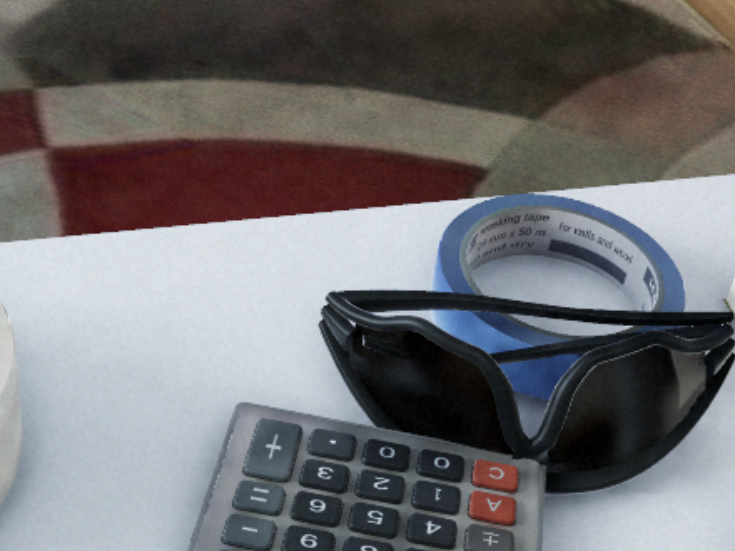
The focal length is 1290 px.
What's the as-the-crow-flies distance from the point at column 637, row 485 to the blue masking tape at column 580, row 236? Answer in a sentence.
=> The point at column 637, row 485 and the blue masking tape at column 580, row 236 sit about 4.6 inches from each other.
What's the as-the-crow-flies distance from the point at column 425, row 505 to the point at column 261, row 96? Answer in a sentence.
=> The point at column 425, row 505 and the point at column 261, row 96 sit about 38.1 inches from each other.
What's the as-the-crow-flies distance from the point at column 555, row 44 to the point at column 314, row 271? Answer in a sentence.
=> The point at column 555, row 44 and the point at column 314, row 271 sit about 41.2 inches from each other.
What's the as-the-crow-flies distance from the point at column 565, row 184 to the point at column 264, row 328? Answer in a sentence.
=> The point at column 565, row 184 and the point at column 264, row 328 sit about 33.0 inches from each other.
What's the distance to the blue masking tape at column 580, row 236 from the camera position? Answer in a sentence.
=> The camera sees the blue masking tape at column 580, row 236 at a depth of 20.2 inches.
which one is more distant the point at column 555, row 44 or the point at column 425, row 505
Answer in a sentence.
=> Comparing the point at column 425, row 505 and the point at column 555, row 44, the more distant object is the point at column 555, row 44.
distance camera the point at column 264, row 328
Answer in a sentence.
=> The estimated depth of the point at column 264, row 328 from the camera is 18.6 inches.
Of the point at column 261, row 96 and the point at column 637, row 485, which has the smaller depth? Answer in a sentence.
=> Measured from the camera, the closer of the point at column 261, row 96 and the point at column 637, row 485 is the point at column 637, row 485.
